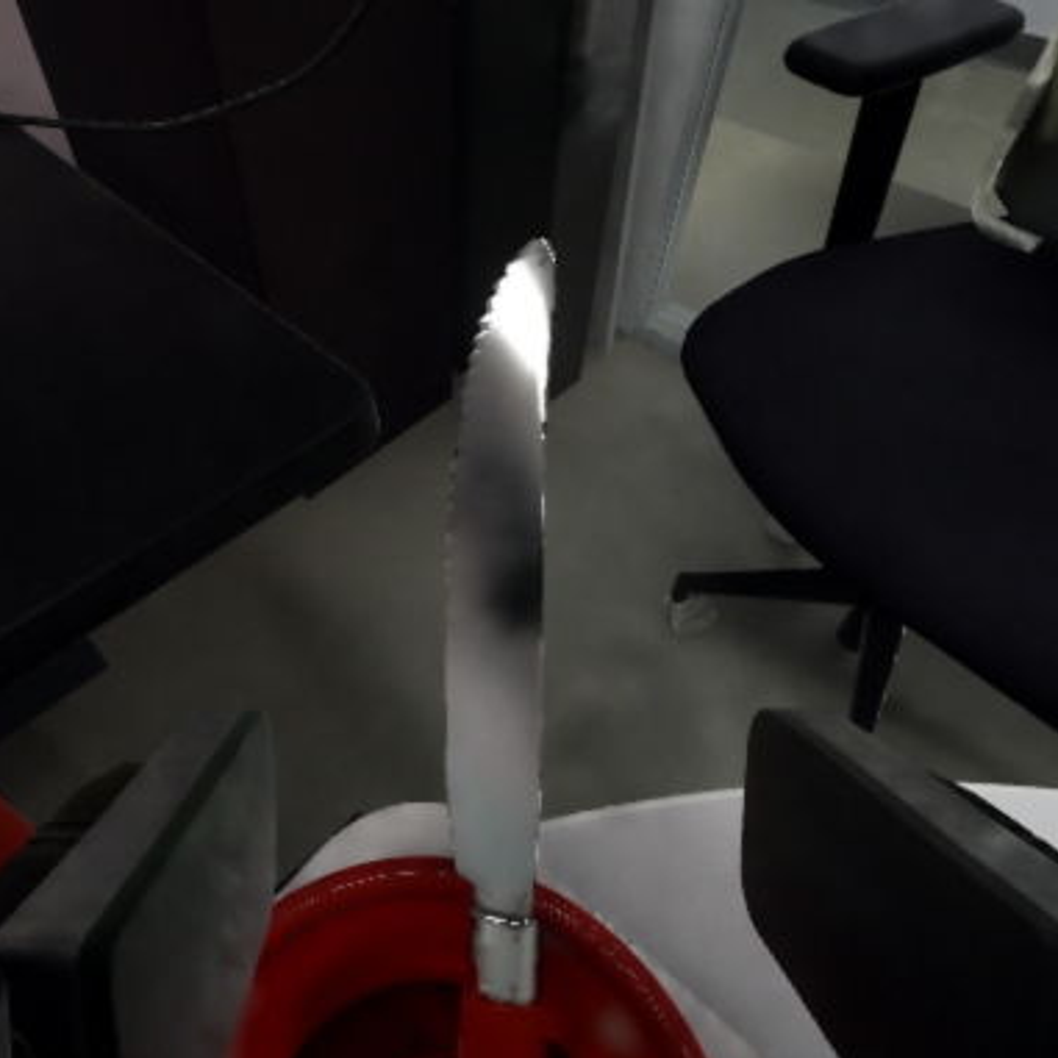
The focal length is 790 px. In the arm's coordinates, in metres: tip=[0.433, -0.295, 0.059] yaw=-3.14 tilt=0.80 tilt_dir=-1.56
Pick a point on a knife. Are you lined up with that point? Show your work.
Knife: at (498, 415)
Going straight down, the gripper lands at: (478, 946)
Gap right in the image: about 0.003 m
Gap up in the image: about 0.065 m
Image right, in the arm's axes = (cos(yaw), sin(yaw)) = (cos(-3.14), sin(-3.14)) = (-1.000, -0.002)
Image up, in the arm's axes = (-sin(yaw), cos(yaw)) = (0.002, -1.000)
Move = gap right * image right + gap up * image up = 0.003 * (-1.000, -0.002) + 0.065 * (0.002, -1.000) = (-0.003, -0.065) m
Target = tip + move = (0.433, -0.295) + (-0.003, -0.065) = (0.430, -0.360) m
Length of the move = sqrt((-0.003)^2 + (-0.065)^2) = 0.065 m
Lined up (within 0.02 m)? 0.065 >= 0.02, so no
